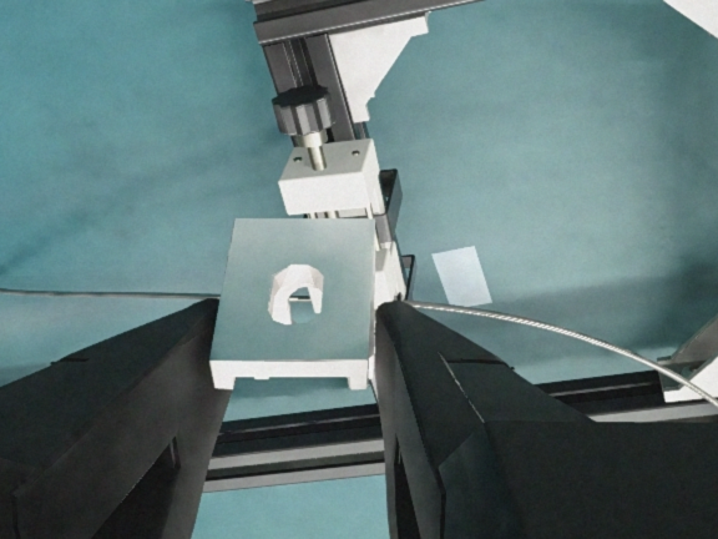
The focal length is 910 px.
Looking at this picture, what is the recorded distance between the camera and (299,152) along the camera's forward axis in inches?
10.57

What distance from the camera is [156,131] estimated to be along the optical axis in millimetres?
320

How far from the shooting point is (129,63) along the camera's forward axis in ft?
1.004

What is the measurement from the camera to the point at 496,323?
0.350 meters

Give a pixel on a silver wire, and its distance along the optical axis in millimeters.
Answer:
(524, 321), 277 millimeters

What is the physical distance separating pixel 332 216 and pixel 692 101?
12.4 cm

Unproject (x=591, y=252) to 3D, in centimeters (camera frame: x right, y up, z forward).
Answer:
(8.4, 0.6, 32.8)

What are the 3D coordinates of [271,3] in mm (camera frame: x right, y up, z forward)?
(-24, 74, 255)

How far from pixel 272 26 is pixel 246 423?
0.171 m

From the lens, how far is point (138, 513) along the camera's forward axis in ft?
0.325

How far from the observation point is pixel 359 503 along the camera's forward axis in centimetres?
41.5

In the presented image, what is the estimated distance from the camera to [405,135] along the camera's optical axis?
0.310m

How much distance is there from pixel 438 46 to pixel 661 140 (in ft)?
0.264

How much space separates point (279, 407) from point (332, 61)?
17.7cm

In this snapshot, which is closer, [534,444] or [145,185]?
[534,444]

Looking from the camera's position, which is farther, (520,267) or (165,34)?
(520,267)

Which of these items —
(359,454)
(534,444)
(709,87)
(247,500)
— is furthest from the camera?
(247,500)

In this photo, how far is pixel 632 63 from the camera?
0.287 meters
